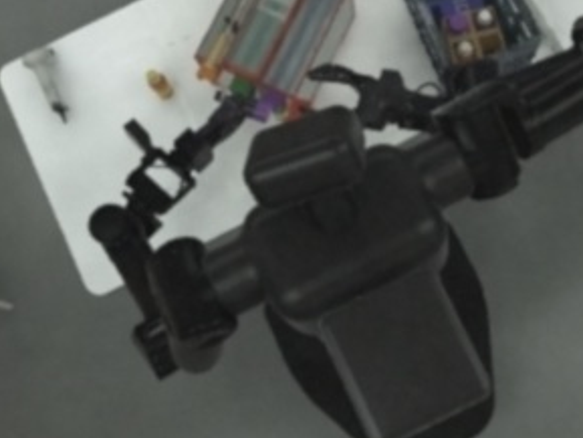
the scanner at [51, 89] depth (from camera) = 1.83 metres.
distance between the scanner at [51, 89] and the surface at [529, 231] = 1.44 metres.
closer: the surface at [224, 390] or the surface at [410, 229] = The surface at [410, 229].
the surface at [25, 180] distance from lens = 2.67 metres.
